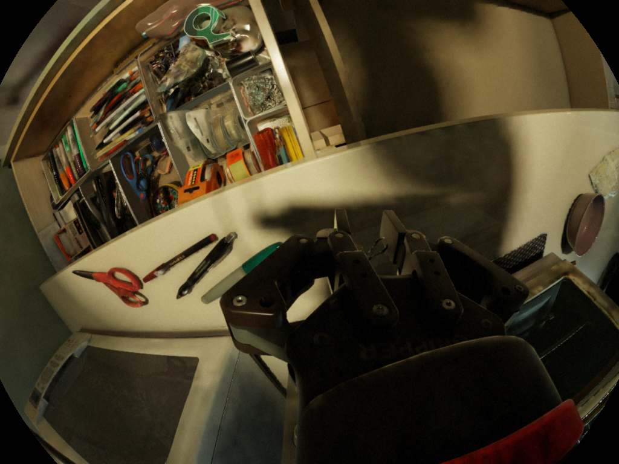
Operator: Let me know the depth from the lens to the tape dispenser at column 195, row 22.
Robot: 234 mm.
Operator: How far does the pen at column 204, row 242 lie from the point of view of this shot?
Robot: 241 mm.
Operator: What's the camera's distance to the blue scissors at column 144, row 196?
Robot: 407 mm.
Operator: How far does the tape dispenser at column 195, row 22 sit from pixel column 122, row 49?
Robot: 194 mm.
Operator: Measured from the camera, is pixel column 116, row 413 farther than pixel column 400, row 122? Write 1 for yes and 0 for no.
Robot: 0
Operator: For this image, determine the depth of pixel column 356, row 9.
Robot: 288 mm.
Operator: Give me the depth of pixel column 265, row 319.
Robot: 74 mm.
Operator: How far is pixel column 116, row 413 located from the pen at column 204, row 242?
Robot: 267 mm.
